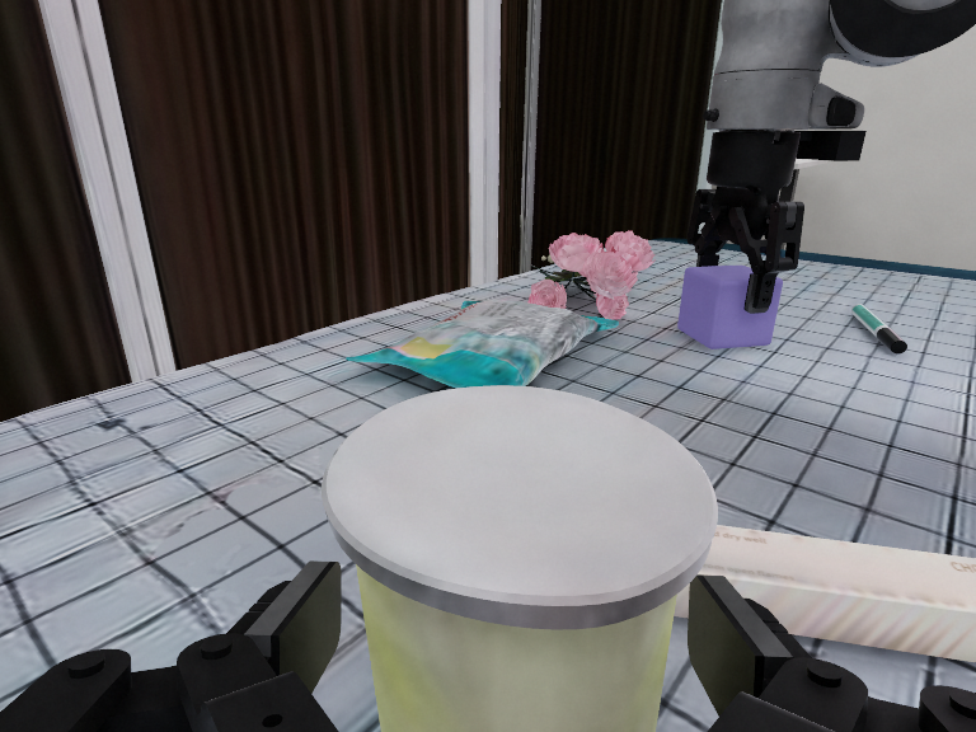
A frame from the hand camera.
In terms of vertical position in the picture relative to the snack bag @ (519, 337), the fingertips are further down.
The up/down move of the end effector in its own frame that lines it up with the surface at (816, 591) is 4.0 centimeters down.
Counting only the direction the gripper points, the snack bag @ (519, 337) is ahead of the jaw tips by 34.7 centimeters.
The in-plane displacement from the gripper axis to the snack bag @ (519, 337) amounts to 0.4 centimeters to the right and 6.1 centimeters up.
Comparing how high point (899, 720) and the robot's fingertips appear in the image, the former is lower.
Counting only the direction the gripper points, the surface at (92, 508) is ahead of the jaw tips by 17.1 centimeters.
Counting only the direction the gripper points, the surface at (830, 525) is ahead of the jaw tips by 17.7 centimeters.
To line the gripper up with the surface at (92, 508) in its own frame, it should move 24.3 centimeters to the left and 3.6 centimeters down.
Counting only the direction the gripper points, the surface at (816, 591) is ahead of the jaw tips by 9.4 centimeters.
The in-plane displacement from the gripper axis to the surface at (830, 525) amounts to 17.5 centimeters to the right and 4.1 centimeters down.
